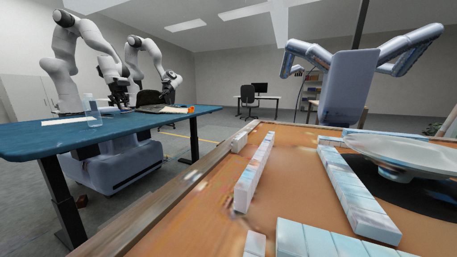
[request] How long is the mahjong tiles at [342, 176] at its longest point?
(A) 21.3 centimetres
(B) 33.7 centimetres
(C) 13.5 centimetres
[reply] A
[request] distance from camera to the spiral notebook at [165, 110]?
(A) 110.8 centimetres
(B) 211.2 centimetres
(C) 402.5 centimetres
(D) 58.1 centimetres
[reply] A
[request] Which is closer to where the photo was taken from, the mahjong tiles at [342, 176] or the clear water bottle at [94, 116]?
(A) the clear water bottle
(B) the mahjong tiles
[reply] B
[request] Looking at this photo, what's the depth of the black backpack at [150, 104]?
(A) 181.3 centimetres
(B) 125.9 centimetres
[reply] B
